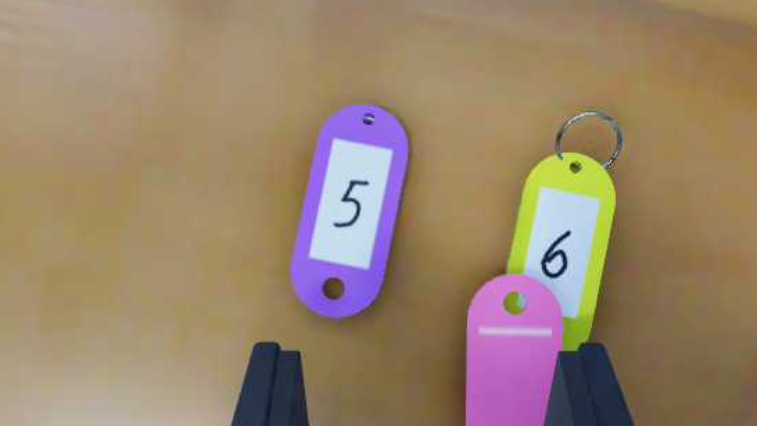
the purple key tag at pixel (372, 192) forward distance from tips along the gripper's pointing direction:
6.3 centimeters
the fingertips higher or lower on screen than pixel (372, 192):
lower
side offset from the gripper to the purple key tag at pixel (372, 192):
left: 1.1 centimeters
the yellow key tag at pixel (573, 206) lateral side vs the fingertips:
right
